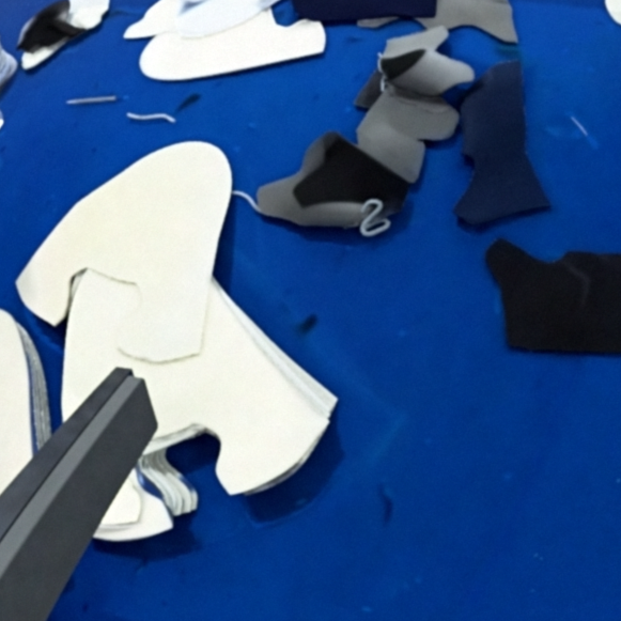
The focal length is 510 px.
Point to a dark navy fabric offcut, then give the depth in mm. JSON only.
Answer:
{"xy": [359, 1], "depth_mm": 753}

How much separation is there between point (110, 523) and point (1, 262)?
1.390 ft

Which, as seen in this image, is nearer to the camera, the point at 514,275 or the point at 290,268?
the point at 514,275

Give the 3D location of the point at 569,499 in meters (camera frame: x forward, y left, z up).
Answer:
(0.459, -0.253, -0.208)

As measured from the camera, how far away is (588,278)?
52.9 cm

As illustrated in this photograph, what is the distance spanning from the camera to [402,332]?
0.553 metres

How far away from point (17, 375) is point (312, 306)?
1.217 feet

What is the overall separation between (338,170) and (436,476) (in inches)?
14.56

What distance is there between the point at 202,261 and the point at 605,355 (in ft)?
1.521

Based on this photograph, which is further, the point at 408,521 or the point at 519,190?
the point at 519,190

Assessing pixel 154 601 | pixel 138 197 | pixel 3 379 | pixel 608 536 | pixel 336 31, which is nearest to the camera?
pixel 608 536

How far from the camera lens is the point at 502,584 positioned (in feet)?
1.451

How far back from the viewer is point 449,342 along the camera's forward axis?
1.773ft

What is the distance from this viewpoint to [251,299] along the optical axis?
594 mm

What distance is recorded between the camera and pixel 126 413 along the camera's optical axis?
0.081 meters

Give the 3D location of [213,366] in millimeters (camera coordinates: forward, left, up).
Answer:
(519, 100, -58)

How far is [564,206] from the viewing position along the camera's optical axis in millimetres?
574

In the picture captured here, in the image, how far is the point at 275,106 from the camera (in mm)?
699
